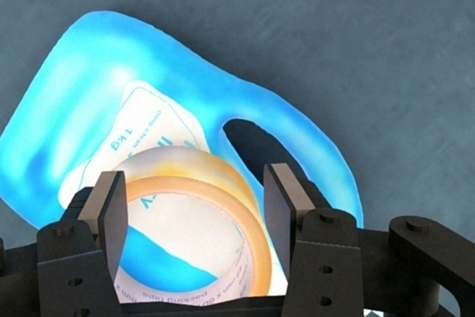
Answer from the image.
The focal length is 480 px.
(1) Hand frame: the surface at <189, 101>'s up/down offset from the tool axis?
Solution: Up 1.1 cm
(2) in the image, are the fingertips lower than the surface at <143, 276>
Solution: No
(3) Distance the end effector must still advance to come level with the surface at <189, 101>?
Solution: 9.7 cm
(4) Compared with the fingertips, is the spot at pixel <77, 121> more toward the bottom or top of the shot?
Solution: Top
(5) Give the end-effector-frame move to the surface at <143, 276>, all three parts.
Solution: Left 2.7 cm, down 9.1 cm, forward 9.9 cm
